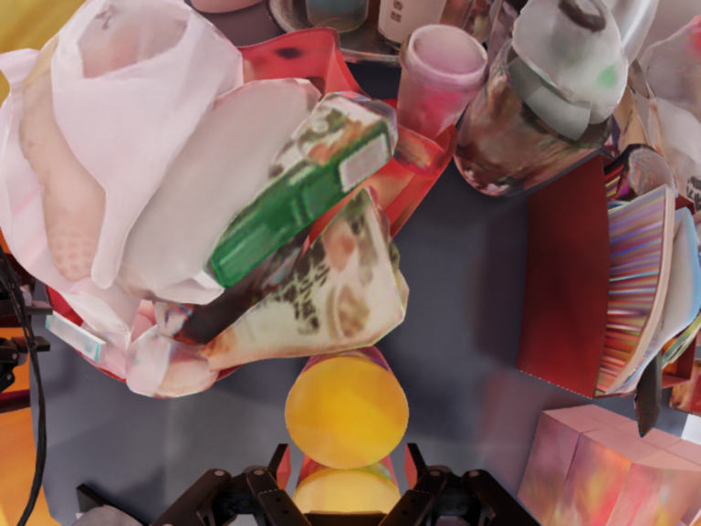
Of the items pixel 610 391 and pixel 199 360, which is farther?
pixel 199 360

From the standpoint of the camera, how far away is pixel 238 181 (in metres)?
0.16

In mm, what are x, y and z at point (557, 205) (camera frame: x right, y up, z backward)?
(169, 47, -214)

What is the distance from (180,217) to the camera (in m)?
0.16

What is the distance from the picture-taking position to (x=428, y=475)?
0.394ft

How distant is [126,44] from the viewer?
13.5 centimetres

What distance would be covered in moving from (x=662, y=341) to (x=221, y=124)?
299 millimetres

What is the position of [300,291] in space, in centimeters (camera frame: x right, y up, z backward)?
(-3.0, -1.7, -18.7)

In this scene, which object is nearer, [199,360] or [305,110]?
[305,110]

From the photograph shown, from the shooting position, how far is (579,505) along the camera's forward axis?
14.6cm

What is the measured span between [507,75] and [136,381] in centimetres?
33.8

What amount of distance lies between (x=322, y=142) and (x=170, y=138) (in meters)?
0.10

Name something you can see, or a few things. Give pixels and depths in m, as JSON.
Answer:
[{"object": "small pink cup", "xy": [447, 60], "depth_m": 0.155}, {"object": "beige food packet", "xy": [303, 320], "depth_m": 0.181}, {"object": "red box", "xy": [571, 341], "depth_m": 0.177}]

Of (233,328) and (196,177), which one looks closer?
(196,177)

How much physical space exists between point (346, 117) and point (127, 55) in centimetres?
15.7

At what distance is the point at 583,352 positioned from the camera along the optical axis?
162mm

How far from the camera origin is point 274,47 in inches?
9.03

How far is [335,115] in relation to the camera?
0.549 ft
